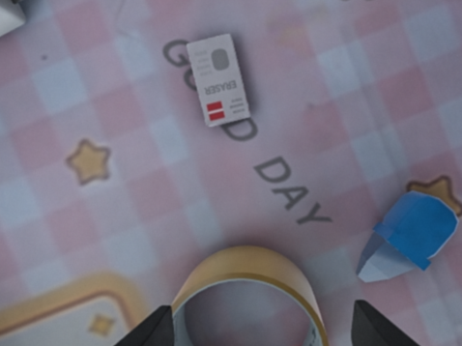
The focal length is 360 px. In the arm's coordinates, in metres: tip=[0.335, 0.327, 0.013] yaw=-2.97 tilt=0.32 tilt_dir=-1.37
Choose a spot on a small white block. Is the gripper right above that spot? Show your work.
Small white block: at (215, 56)
Spot straight below the gripper: (264, 234)
Offset right in the image ≈ -0.028 m
Offset up in the image ≈ 0.101 m
Image right, in the arm's axes = (cos(yaw), sin(yaw)) = (cos(-2.97), sin(-2.97)) = (-0.985, -0.171)
Image up, in the arm's axes = (-sin(yaw), cos(yaw)) = (0.171, -0.985)
Move = offset right × image right + offset up × image up = -0.028 × (-0.985, -0.171) + 0.101 × (0.171, -0.985) = (0.045, -0.095) m
Target = tip + move = (0.335, 0.327) + (0.045, -0.095) = (0.380, 0.232) m
Distance to move = √(0.045² + (-0.095)²) = 0.105 m
Lined up (within 0.02 m)? 0.105 ≥ 0.02, so no
